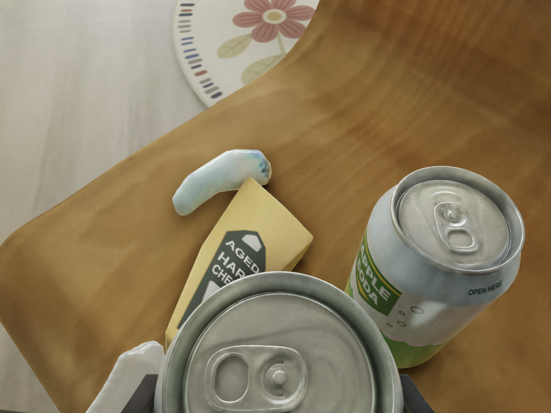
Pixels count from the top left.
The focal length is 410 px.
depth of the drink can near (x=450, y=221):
7 inches
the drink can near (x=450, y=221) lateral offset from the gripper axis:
3 inches right
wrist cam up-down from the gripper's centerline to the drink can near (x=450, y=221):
2 inches up
